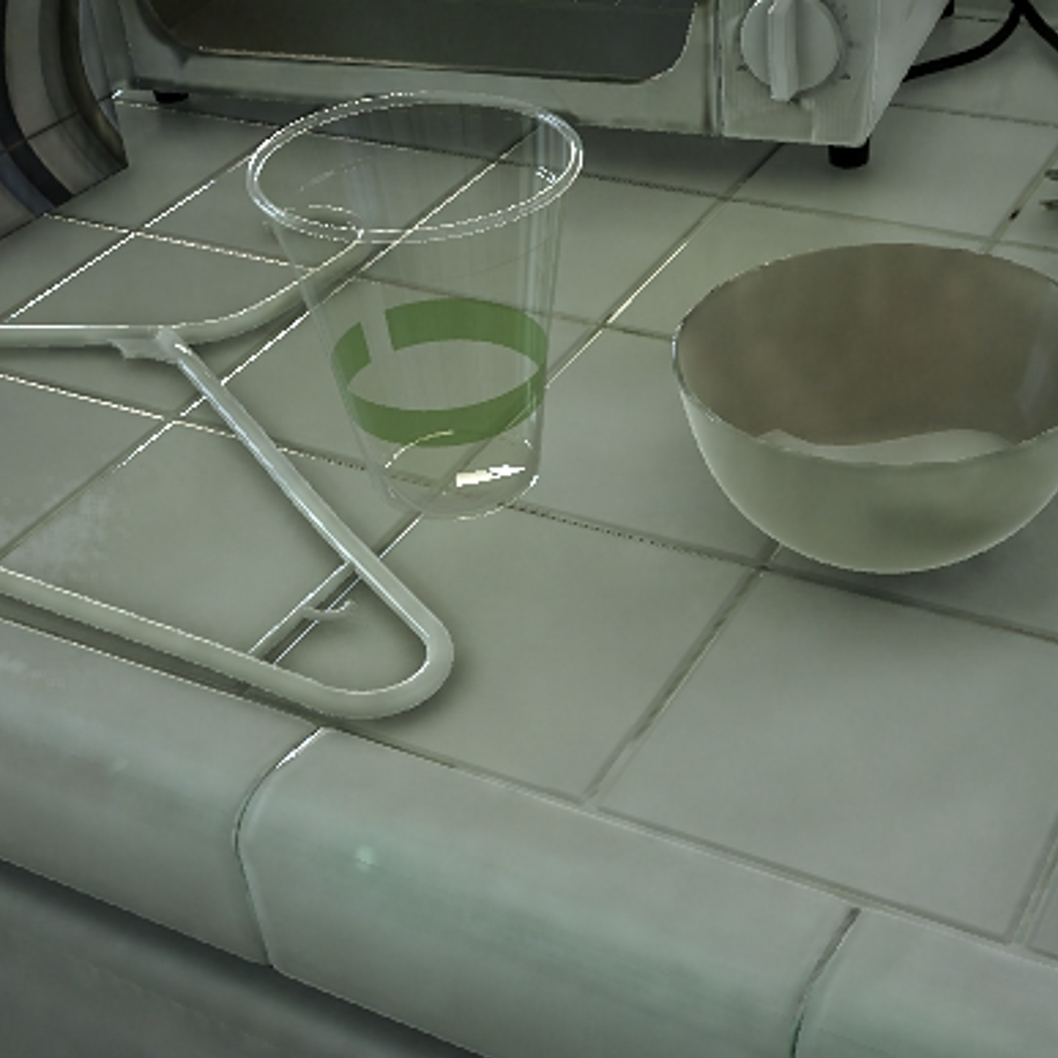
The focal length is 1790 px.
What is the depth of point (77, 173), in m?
0.78
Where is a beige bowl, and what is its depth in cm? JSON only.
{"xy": [892, 364], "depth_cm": 57.2}
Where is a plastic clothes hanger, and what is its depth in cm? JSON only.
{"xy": [157, 635], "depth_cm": 51.6}
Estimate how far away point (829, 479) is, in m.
0.47
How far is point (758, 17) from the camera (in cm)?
69.2
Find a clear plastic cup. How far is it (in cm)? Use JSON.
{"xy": [471, 192], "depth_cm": 56.3}
